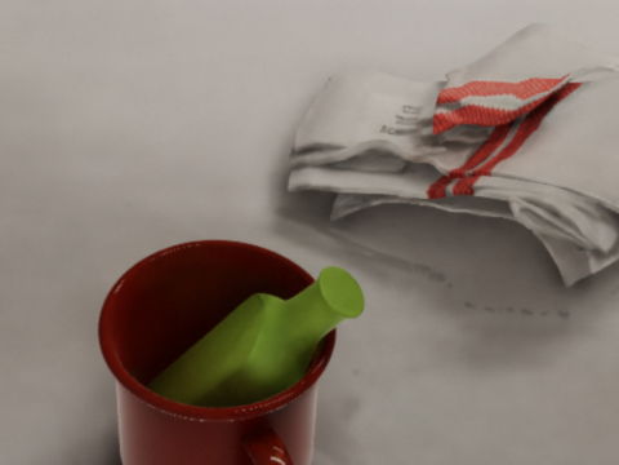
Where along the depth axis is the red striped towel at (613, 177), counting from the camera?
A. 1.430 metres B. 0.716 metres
B. 0.716 metres
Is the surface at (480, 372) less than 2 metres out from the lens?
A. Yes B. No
A. Yes
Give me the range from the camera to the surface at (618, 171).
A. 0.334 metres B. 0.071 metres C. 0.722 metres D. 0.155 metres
C. 0.722 metres
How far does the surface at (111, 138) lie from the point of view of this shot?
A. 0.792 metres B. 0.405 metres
A. 0.792 metres
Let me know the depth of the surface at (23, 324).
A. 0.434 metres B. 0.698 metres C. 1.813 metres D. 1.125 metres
B. 0.698 metres
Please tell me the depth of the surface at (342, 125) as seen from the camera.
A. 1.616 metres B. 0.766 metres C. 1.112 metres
B. 0.766 metres
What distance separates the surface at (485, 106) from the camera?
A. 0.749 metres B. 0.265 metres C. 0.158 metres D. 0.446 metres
A. 0.749 metres
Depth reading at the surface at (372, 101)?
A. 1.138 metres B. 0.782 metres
B. 0.782 metres
